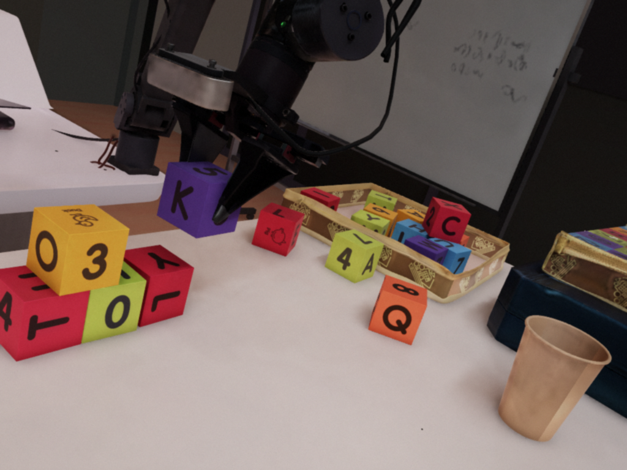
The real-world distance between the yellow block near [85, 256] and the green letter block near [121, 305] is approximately 6.4 centimetres.
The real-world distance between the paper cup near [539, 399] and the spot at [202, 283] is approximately 34.9 centimetres.
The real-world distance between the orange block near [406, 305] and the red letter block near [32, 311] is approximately 36.0 centimetres.
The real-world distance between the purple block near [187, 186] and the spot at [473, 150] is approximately 157.2 centimetres.
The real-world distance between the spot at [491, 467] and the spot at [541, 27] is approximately 160.1 centimetres.
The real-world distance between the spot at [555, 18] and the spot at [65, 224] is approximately 169.0 centimetres.
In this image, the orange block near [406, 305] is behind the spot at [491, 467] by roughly 14.5 centimetres.
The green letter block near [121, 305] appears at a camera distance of 45.6 centimetres.
